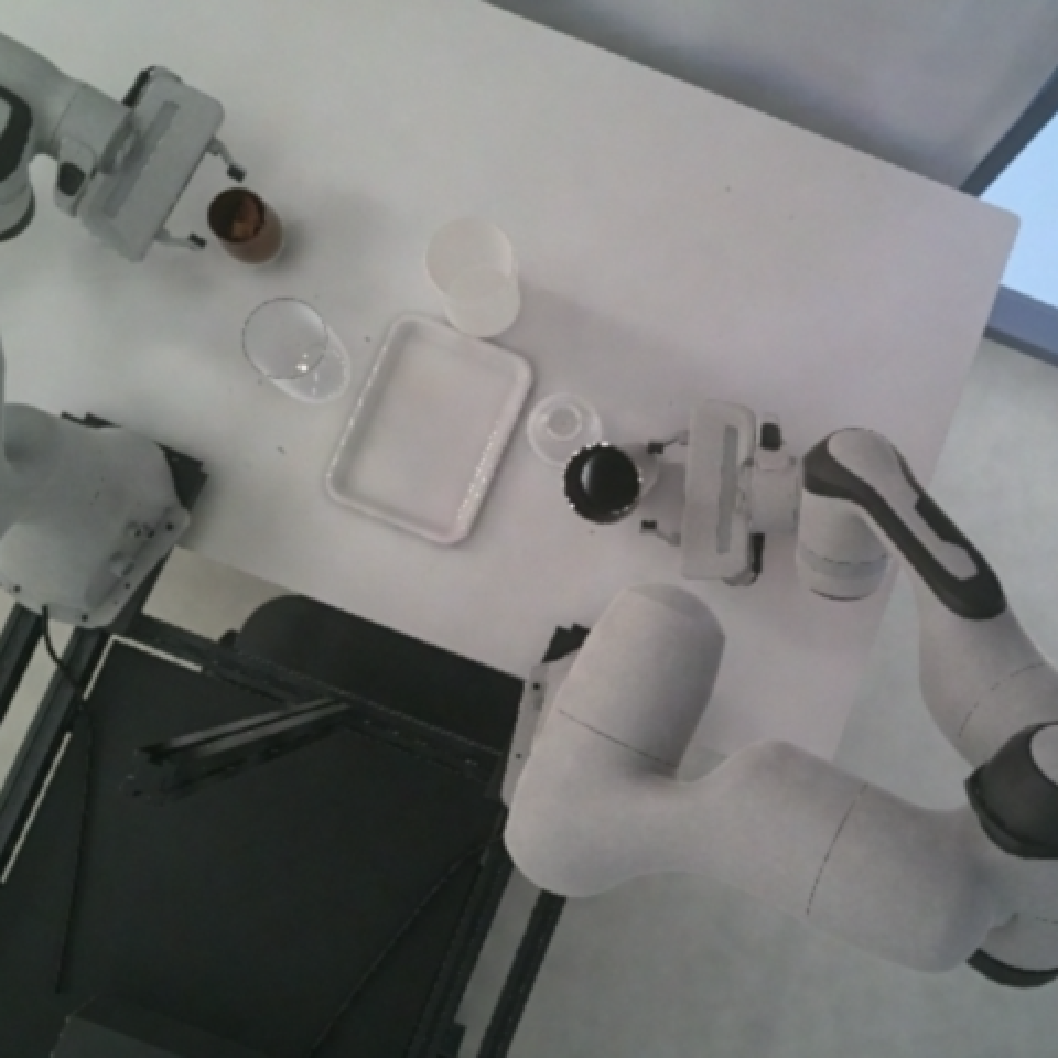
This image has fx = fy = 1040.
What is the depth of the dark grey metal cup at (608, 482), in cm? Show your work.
Physical size ~ 10.4 cm
Opposite edges: (562, 482), (654, 482)
Size in pixels = 654 - 562 = 92 px
Distance = focal length * physical size / size in pixels = 1040 * 10.4 / 92 = 117.6 cm
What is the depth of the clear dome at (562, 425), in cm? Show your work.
Physical size ~ 8.5 cm
Opposite edges: (531, 449), (590, 405)
Size in pixels = sqrt((590 - 531)**2 + (449 - 405)**2) = 74 px
Distance = focal length * physical size / size in pixels = 1040 * 8.5 / 74 = 119.5 cm
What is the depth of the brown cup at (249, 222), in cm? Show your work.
Physical size ~ 7.4 cm
Opposite edges: (222, 250), (268, 204)
Size in pixels = sqrt((268 - 222)**2 + (250 - 204)**2) = 65 px
Distance = focal length * physical size / size in pixels = 1040 * 7.4 / 65 = 118.4 cm
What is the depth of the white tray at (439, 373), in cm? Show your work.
Physical size ~ 23.7 cm
Opposite edges: (389, 522), (468, 335)
Size in pixels = sqrt((468 - 389)**2 + (522 - 335)**2) = 203 px
Distance = focal length * physical size / size in pixels = 1040 * 23.7 / 203 = 121.4 cm
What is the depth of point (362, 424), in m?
1.204
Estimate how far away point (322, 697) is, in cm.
120.7
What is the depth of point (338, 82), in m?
1.250
